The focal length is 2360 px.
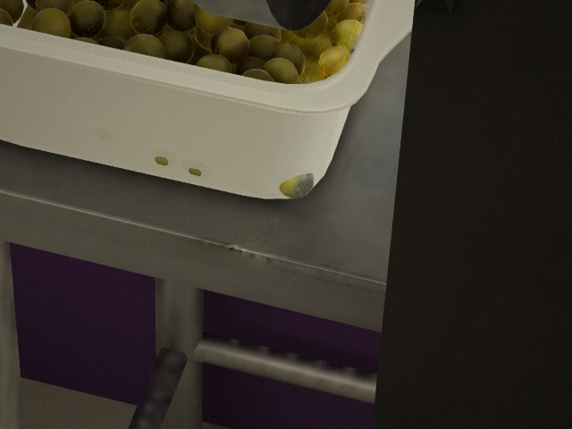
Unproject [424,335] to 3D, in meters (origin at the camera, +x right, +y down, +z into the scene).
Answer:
(0.028, 0.024, 0.470)

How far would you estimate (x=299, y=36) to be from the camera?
1174mm

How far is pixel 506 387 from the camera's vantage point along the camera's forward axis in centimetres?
47.5

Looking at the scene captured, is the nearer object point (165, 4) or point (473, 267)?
point (473, 267)

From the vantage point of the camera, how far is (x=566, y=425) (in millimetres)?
478

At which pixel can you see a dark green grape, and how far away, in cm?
(83, 20), 115.2 cm

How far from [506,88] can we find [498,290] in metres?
0.054

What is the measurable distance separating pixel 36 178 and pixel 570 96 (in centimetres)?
74.7

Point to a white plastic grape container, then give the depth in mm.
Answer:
[37, 113], 1116 mm

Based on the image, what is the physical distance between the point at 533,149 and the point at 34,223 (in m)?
0.738

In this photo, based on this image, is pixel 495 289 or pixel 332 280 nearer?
pixel 495 289

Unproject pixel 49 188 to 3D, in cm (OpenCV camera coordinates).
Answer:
(-11.4, -1.3, 113.5)

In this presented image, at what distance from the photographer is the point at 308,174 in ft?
3.655

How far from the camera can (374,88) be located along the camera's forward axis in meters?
1.187

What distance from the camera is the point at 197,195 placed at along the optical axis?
3.723 ft

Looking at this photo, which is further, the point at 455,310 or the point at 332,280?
the point at 332,280

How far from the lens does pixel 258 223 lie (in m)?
1.124

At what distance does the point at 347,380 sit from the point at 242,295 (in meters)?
0.730

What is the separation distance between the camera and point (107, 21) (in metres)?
1.201
